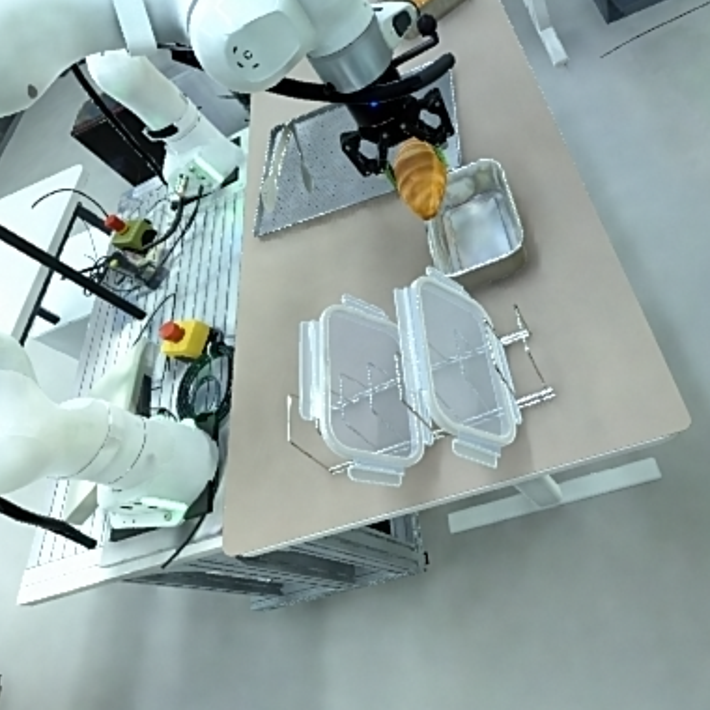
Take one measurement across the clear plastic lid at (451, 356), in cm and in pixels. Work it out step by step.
Actual size ≈ 23.3 cm
Opposite edges: (427, 267), (480, 463)
Apparent size = √((480 − 427)² + (463 − 267)²) = 203 px
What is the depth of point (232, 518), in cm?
71.8
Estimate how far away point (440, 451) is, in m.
0.654
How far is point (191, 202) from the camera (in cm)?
138.8
